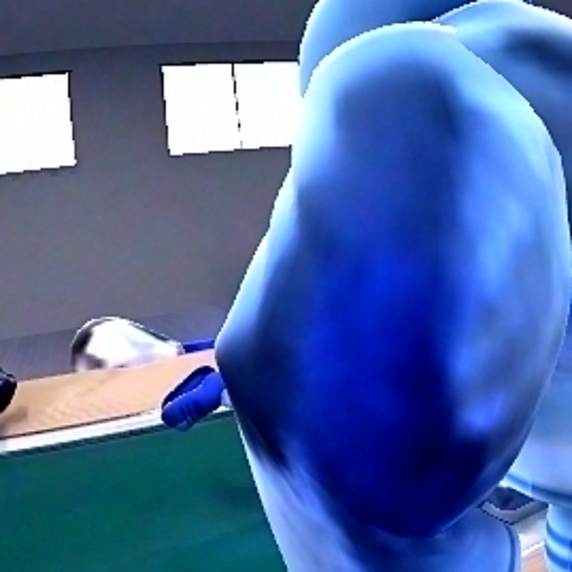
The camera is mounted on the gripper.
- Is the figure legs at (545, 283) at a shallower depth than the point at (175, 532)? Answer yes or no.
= yes
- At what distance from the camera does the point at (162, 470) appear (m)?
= 0.596
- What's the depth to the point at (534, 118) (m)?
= 0.101
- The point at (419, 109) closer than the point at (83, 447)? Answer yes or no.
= yes
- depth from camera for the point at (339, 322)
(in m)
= 0.088
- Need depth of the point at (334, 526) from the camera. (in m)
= 0.088
